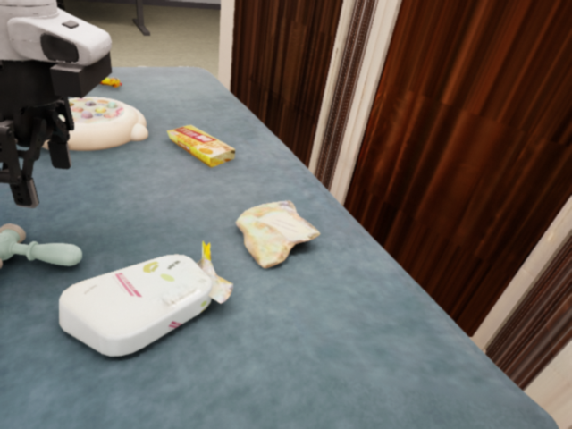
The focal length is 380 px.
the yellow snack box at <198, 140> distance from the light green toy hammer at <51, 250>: 413 mm.
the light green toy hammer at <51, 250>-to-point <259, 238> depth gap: 95 mm.
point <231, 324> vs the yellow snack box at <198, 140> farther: The yellow snack box at <198, 140>.
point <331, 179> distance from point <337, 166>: 130 mm.
